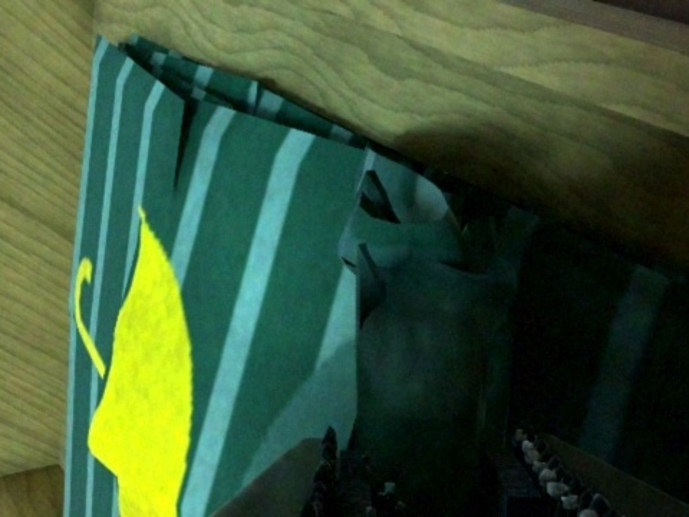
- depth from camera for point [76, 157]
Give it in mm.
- Its depth is about 312 millimeters.
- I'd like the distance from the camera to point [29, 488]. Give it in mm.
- It's about 338 millimeters away.
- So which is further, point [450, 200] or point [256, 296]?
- Point [256, 296] is more distant.
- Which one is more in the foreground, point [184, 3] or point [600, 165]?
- Pretty sure it's point [600, 165].
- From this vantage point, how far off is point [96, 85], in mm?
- Estimated at 259 millimeters.
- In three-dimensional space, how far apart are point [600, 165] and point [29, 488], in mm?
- approx 259 millimeters
